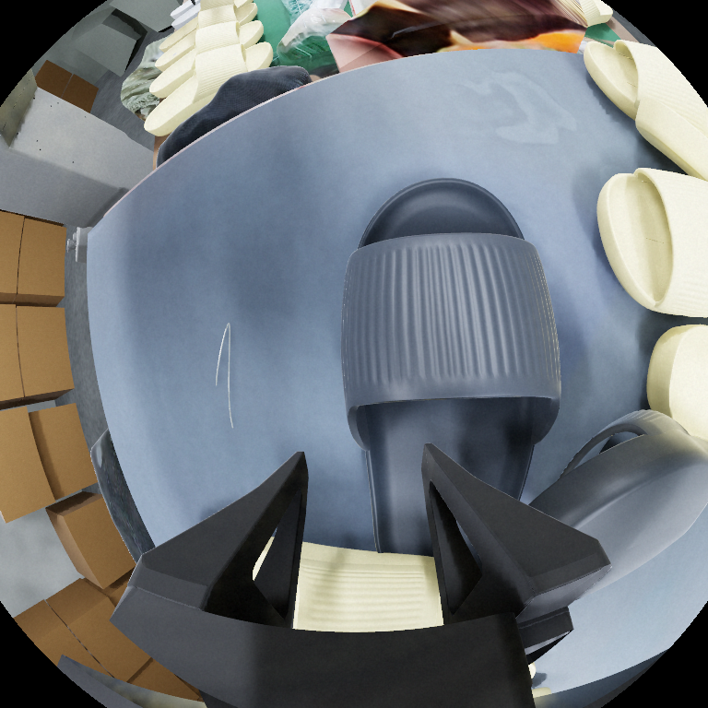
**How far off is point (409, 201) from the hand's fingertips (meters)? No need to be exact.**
It's 0.14 metres.

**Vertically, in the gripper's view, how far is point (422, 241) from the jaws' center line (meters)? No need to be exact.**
Just 0.08 metres up.

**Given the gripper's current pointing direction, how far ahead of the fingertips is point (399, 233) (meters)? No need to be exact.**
Around 0.09 metres forward.

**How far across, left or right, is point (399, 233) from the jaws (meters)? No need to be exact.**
That's 0.02 metres right.

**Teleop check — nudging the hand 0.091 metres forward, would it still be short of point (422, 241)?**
No

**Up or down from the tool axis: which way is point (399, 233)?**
Move up.

